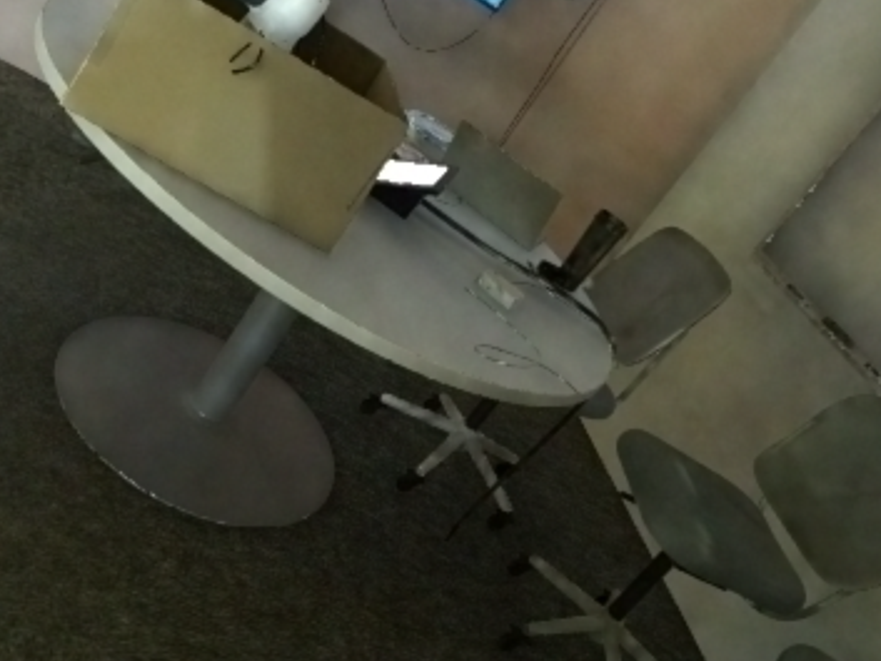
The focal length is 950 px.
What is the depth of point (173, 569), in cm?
185.0
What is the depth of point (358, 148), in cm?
153.9
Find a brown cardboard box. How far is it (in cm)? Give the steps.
Pixel: (303, 148)
Opposite edges: (112, 12), (386, 164)
Size in the image = sqrt((386 - 112)**2 + (164 - 12)**2) = 313 px
Real size ~ 45.9 cm
Distance from the camera = focal length * real size / size in the image = 950 * 45.9 / 313 = 139.3 cm
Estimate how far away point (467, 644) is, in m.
2.22
